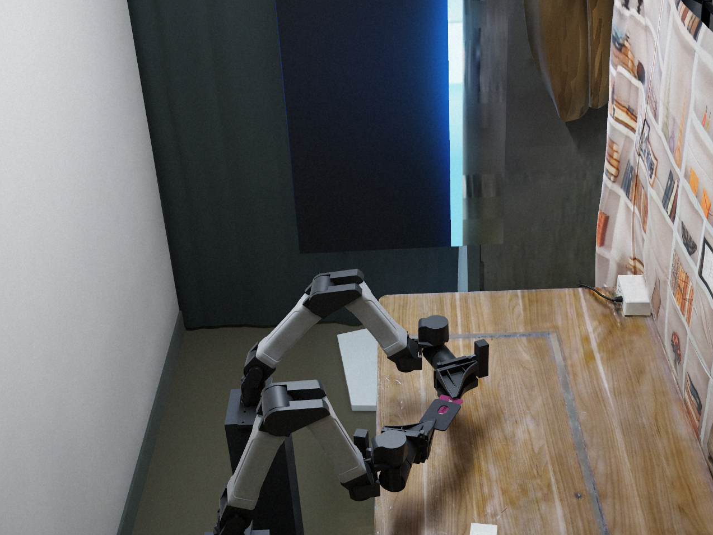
- closest between pixel (448, 316) and the card holder at pixel (450, 414): The card holder at pixel (450, 414)
- 3D distance between the card holder at pixel (450, 414) and the white power outlet box at pixel (634, 287): 0.8 m
- straight-line distance pixel (448, 316) to pixel (64, 488): 1.1 m
- pixel (290, 512) → pixel (494, 69) length: 1.9 m
- further back: the white power outlet box at pixel (634, 287) or pixel (510, 434): The white power outlet box at pixel (634, 287)
- range pixel (510, 434) to pixel (416, 305): 0.6 m
- pixel (494, 69) distance to camera: 3.9 m
- range to pixel (290, 512): 2.8 m
